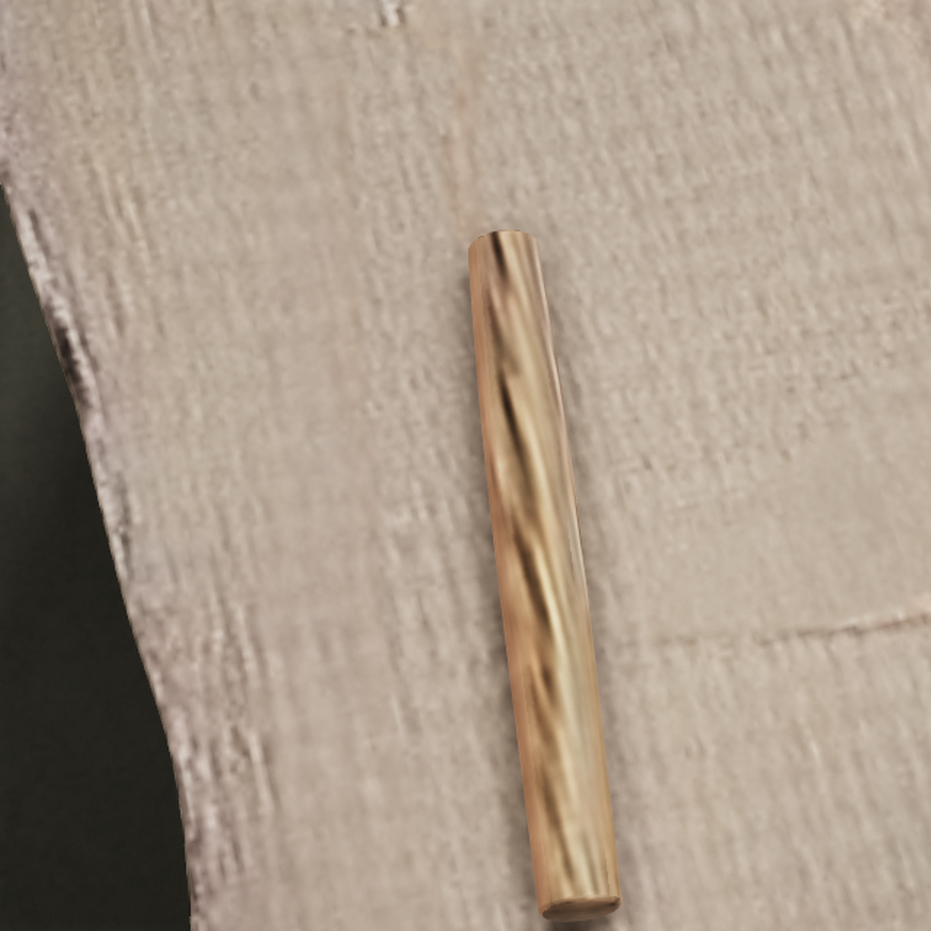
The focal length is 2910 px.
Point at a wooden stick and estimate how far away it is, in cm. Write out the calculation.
Location: (572, 829)
Edges: (497, 580), (584, 570)
Size in pixels = √((584 − 497)² + (580 − 570)²) = 88 px
Actual size ≈ 2.0 cm
Depth = focal length × actual size / size in pixels = 2910 × 2.0 / 88 = 66.1 cm
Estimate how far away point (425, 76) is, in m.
0.753
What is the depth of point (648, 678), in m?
0.689
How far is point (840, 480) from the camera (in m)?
0.712
